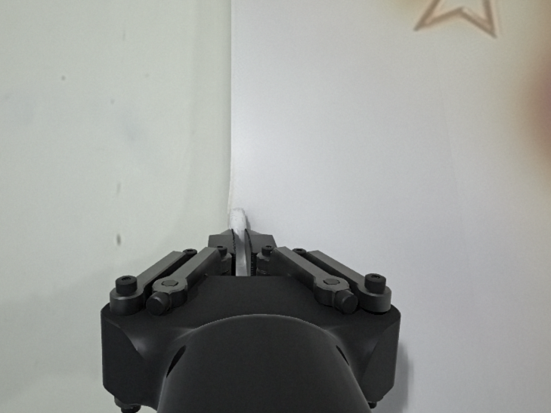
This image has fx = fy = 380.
the surface at 295,361 depth value: 0.079 m.
the surface at 496,53 depth value: 0.257 m.
the surface at 354,393 depth value: 0.081 m.
the surface at 332,29 depth value: 0.273 m.
the surface at 20,97 depth value: 0.339 m.
the surface at 145,240 depth value: 0.285 m.
